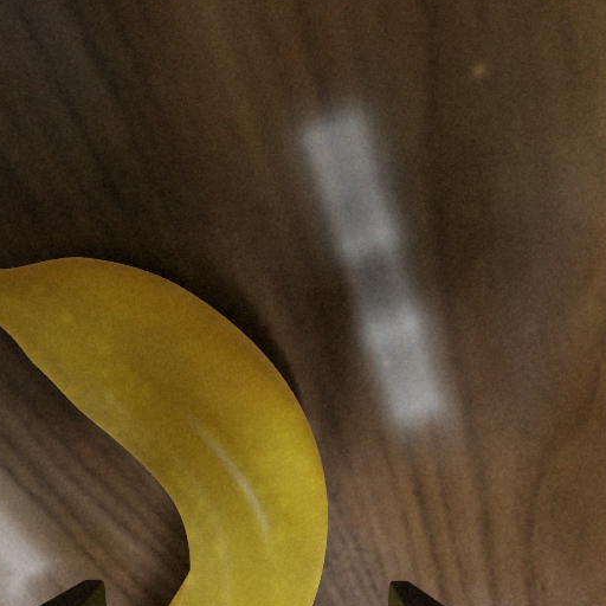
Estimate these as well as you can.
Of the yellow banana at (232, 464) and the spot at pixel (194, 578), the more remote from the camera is the spot at pixel (194, 578).
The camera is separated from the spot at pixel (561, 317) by 128 mm.
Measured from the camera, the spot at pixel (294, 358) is 128 mm away.
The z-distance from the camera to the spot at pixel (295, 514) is 110 mm.
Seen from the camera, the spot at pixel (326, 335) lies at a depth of 126 mm.
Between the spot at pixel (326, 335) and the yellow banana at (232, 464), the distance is 39 mm.
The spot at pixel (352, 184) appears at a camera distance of 110 mm.
